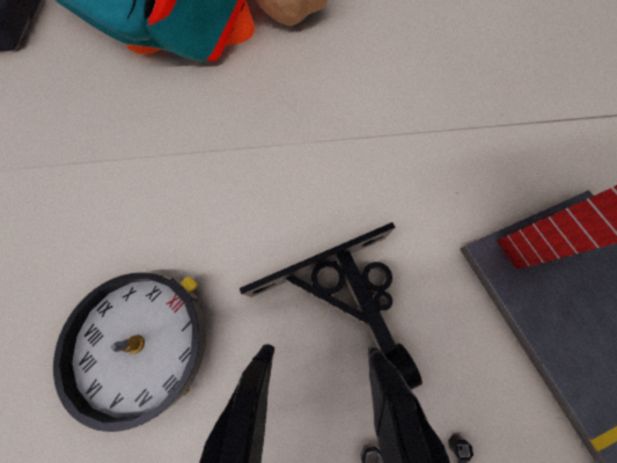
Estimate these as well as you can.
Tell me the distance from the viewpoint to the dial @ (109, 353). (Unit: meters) 0.186
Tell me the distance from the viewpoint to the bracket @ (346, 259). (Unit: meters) 0.194
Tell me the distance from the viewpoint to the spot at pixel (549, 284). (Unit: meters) 0.194
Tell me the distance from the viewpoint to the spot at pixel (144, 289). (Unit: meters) 0.199
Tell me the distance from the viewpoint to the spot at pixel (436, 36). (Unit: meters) 0.288
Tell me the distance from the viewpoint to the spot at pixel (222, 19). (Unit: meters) 0.256
